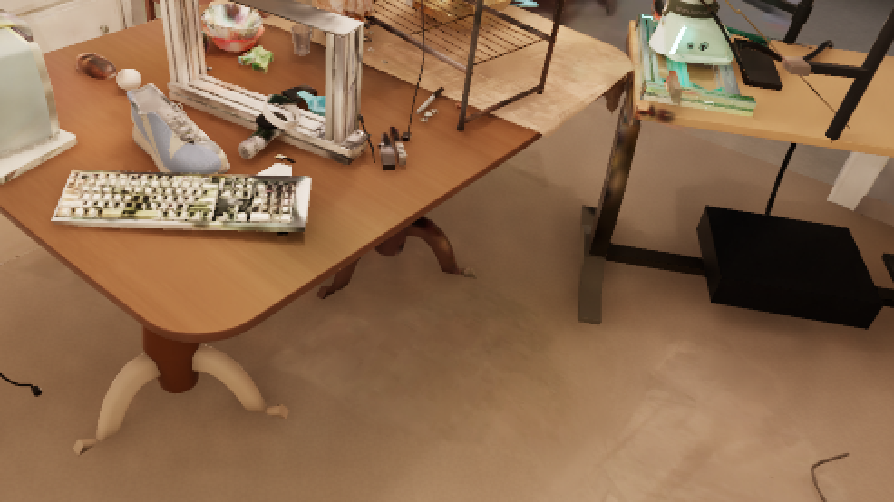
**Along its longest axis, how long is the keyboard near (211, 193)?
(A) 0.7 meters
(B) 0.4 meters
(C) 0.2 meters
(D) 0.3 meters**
B

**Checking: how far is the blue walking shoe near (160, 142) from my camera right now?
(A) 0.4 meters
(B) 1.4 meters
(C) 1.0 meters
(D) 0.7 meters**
B

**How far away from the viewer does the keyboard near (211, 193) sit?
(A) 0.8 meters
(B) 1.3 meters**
B

